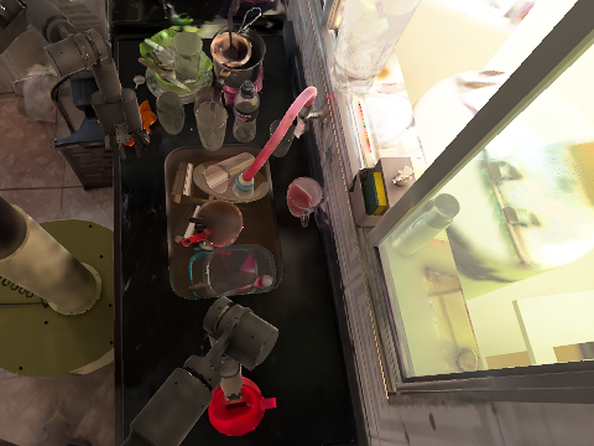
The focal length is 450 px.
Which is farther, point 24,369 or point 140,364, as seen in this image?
point 24,369

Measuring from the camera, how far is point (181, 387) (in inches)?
22.88

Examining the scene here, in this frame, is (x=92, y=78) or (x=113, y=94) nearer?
(x=113, y=94)

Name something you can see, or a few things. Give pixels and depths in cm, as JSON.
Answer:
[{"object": "blender jug", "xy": [360, 46], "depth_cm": 96.2}, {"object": "grey-green glass", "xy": [168, 120], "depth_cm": 120.2}, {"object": "tap", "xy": [241, 188], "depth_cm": 101.0}, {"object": "clear plastic container", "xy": [228, 276], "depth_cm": 121.5}, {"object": "coffee filter", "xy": [243, 47], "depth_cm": 120.2}]

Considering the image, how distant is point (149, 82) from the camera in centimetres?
131.1

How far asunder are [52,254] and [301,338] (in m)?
0.698

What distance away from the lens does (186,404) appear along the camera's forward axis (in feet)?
1.880

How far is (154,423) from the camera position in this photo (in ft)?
1.812

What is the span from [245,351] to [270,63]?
1050 mm

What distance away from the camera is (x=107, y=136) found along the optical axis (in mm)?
1069

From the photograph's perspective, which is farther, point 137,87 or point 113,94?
point 137,87

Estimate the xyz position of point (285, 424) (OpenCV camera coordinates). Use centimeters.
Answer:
(-2.8, 47.5, 106.1)

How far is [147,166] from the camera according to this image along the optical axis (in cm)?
124.1

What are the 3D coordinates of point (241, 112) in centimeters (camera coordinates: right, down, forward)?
(-14.5, -29.0, 116.9)

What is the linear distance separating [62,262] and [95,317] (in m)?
0.383

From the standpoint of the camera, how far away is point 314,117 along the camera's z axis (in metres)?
1.153

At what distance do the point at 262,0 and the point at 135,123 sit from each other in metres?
0.656

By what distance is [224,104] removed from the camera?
4.429 ft
